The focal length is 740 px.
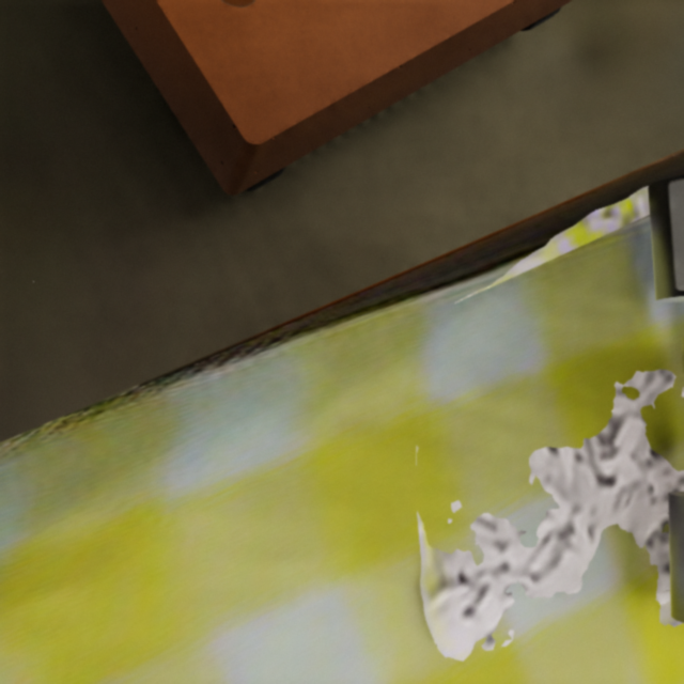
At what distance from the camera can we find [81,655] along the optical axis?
0.496 ft

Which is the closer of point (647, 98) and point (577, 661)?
point (577, 661)

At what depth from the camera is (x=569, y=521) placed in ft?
0.595

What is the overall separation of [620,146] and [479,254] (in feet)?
3.247

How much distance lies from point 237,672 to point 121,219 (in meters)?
0.791

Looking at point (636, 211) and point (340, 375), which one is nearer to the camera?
point (340, 375)

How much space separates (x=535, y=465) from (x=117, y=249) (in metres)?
0.776

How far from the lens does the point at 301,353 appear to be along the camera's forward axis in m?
0.170

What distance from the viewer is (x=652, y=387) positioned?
19.1cm

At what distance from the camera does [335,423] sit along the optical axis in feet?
0.554

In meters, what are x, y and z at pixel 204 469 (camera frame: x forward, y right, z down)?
(0.160, -0.030, 0.028)

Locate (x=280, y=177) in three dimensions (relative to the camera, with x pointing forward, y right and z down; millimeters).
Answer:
(936, -77, -206)

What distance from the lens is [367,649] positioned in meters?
0.167

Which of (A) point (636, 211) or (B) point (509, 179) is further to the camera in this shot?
(B) point (509, 179)

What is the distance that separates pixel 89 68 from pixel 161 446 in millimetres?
846

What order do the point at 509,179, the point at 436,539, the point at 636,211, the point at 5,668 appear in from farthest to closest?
the point at 509,179 > the point at 636,211 > the point at 436,539 > the point at 5,668

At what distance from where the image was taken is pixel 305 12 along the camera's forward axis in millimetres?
622

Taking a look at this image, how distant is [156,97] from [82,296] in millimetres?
258

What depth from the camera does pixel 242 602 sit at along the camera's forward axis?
0.526 ft

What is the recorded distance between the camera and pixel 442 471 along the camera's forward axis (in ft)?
0.573

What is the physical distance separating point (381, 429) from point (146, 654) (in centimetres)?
6.9

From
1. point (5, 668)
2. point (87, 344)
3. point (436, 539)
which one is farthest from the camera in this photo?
point (87, 344)

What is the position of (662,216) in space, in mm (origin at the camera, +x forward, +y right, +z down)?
(179, 77, -30)
